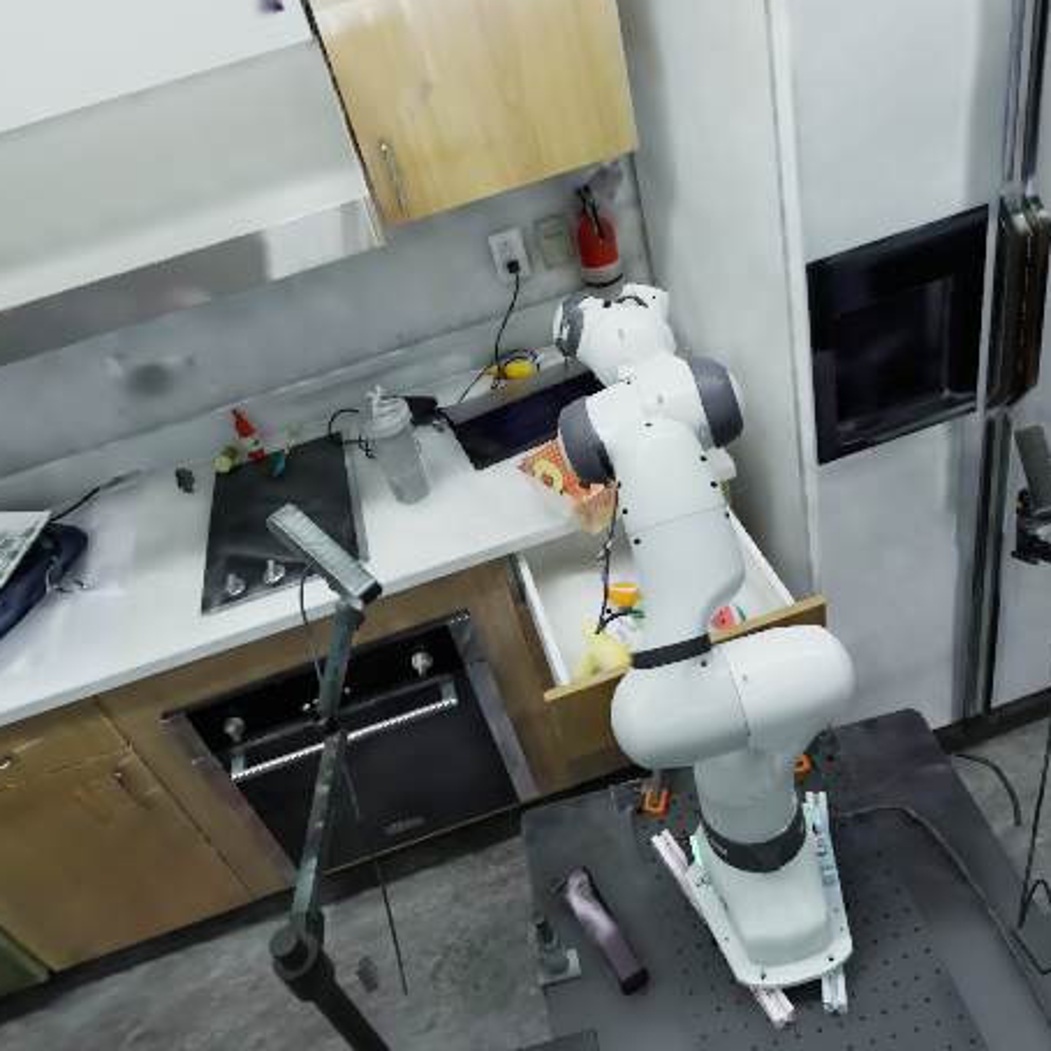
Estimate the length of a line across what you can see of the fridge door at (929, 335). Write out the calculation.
True size ≈ 34.7 cm
Endpoints: (794, 335), (1023, 335)
Size in pixels = 1023 − 794 = 229 px
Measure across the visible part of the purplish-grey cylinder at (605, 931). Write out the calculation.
True size ≈ 16.1 cm
Endpoints: (566, 877), (644, 985)
Size in pixels = √((644 − 566)² + (985 − 877)²) = 133 px
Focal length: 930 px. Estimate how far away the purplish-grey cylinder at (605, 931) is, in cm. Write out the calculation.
Distance from the camera = focal length × true size ÷ size in pixels = 930 × 16.1 ÷ 133 = 112.6 cm
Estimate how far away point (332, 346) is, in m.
2.034
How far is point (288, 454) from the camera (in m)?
2.014
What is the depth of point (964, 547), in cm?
170.9
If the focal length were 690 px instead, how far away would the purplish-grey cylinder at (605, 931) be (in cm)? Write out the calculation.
Distance from the camera = focal length × true size ÷ size in pixels = 690 × 16.1 ÷ 133 = 83.5 cm
